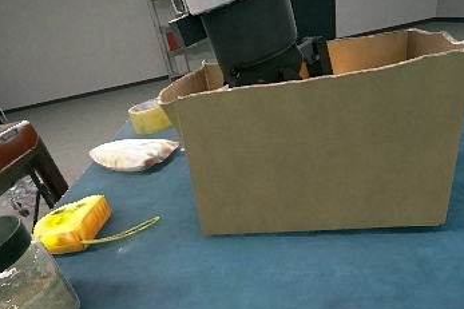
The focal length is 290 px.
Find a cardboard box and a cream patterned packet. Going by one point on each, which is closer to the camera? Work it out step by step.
Cardboard box: at (333, 163), depth ≈ 24.5 cm
Cream patterned packet: at (119, 154), depth ≈ 50.5 cm
Depths: 24.5 < 50.5
Closer to the camera: cardboard box
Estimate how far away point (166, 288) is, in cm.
26.9
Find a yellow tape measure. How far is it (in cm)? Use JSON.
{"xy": [70, 218], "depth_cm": 34.5}
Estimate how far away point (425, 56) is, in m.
0.189
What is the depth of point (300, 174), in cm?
25.6
